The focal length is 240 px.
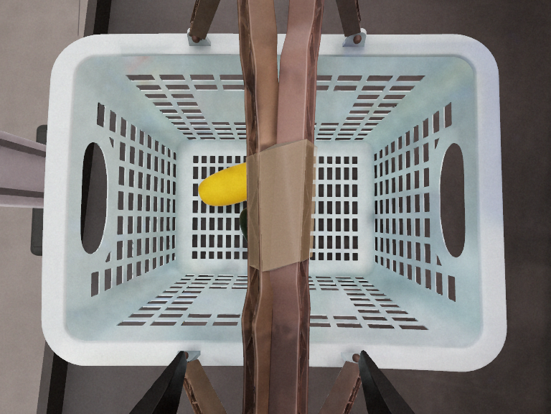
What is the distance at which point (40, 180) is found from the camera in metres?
0.647

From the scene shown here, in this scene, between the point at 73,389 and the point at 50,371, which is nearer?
the point at 50,371

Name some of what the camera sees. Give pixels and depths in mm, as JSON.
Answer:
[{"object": "light blue basket", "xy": [283, 167], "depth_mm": 91}, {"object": "yellow mango", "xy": [214, 193], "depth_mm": 354}]

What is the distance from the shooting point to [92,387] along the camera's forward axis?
39.5cm

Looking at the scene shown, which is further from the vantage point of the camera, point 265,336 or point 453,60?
point 453,60

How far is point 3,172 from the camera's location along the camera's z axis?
1.830 ft

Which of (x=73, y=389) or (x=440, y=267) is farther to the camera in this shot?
(x=73, y=389)

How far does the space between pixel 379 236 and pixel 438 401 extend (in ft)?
0.964

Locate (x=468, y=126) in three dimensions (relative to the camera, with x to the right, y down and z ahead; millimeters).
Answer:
(181, -76, 227)

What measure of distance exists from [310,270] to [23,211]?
154.5 cm

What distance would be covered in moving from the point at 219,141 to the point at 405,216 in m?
0.304

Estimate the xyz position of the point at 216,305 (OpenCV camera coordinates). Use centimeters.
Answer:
(-6.9, 11.4, 28.2)

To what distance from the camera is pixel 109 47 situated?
8.84 inches

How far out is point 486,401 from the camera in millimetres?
396

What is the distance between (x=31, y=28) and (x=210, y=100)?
171.3 cm

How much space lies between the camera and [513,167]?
16.34 inches

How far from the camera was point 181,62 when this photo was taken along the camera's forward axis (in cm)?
23.7

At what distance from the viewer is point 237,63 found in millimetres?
239
